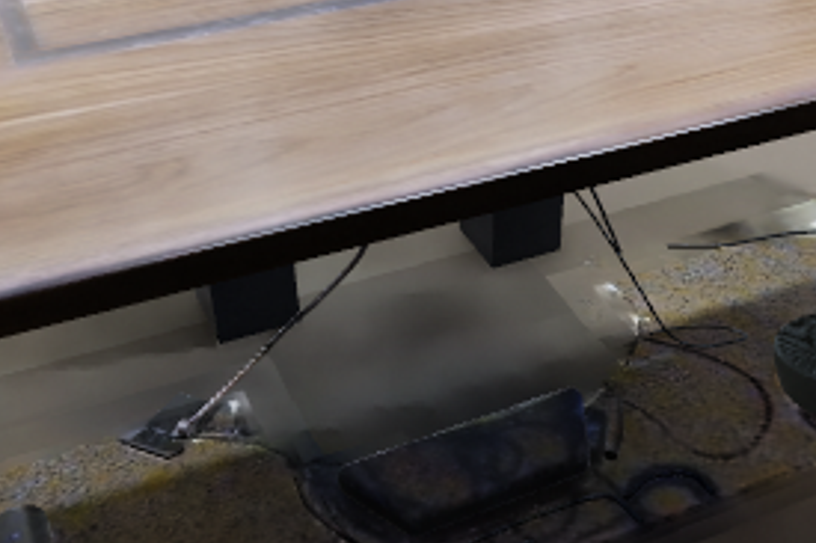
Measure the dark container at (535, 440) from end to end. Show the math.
Physical span ≈ 35.0 cm
Edge pixels: (362, 507), (587, 429)
Span in the image = sqrt((587 - 362)^2 + (507 - 429)^2) = 238 px
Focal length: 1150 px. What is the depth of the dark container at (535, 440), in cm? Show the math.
Distance = focal length * physical span / span in the image = 1150 * 35.0 / 238 = 169.1 cm
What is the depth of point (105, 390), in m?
1.808
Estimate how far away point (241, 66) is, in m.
0.783
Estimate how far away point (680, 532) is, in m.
1.636
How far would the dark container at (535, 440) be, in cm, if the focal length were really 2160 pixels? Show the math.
Distance = focal length * physical span / span in the image = 2160 * 35.0 / 238 = 317.6 cm
